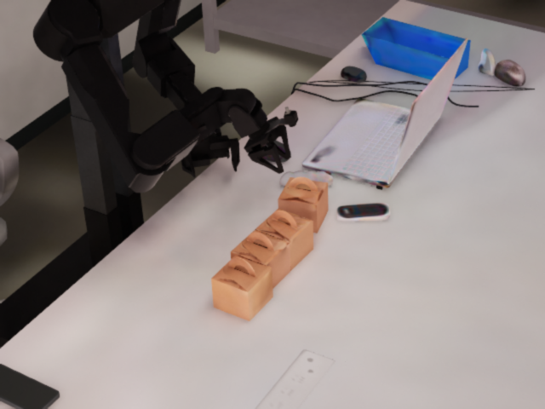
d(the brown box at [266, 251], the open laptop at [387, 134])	67 cm.
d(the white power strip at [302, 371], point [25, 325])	119 cm.
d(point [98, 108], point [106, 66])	11 cm.
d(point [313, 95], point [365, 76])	17 cm.
